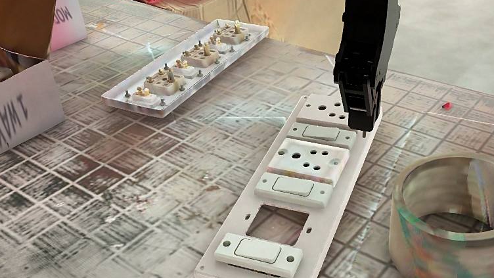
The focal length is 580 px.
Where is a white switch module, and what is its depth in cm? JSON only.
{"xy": [280, 188], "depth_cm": 44.2}
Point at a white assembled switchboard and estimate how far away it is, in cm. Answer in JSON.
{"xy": [223, 42], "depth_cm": 71.8}
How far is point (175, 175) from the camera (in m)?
0.504
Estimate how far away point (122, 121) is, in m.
0.586
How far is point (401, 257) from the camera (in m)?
0.388
